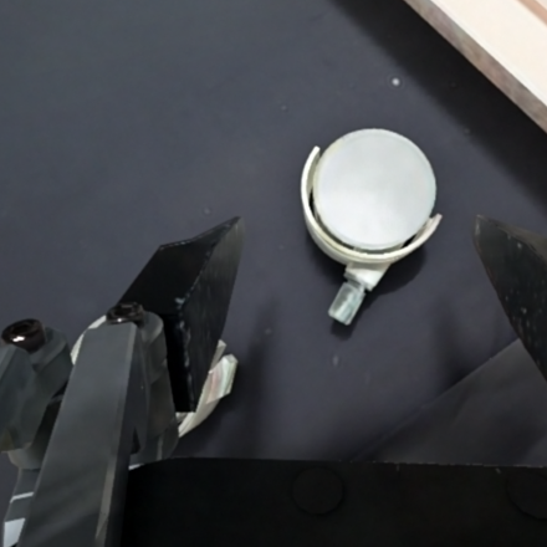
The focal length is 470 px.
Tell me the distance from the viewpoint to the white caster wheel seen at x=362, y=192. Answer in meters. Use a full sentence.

The depth at the white caster wheel seen at x=362, y=192 is 0.156 m.

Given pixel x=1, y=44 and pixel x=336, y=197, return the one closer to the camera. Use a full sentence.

Looking at pixel x=1, y=44 and pixel x=336, y=197, what sits nearer the lens is pixel x=336, y=197.

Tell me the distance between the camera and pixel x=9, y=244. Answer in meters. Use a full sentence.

The range from the camera to pixel x=9, y=244 is 0.210 m.

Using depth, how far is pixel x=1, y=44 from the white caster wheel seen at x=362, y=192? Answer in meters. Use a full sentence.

The direct distance between pixel x=1, y=44 and the white caster wheel seen at x=362, y=192 works out to 0.192 m.

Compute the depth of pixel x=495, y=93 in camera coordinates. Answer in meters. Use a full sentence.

The depth at pixel x=495, y=93 is 0.191 m.

